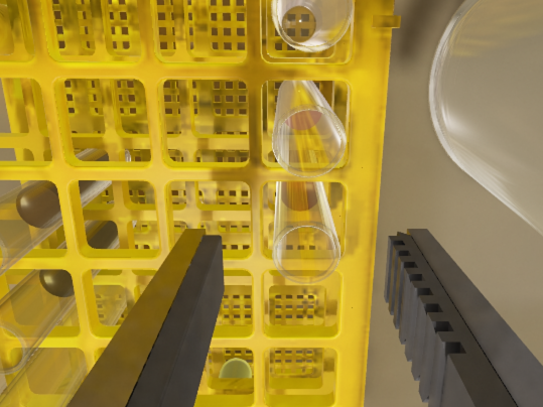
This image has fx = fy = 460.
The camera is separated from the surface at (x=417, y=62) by six inches.
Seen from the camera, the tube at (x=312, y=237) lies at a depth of four inches.
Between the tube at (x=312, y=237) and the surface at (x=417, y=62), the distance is three inches.
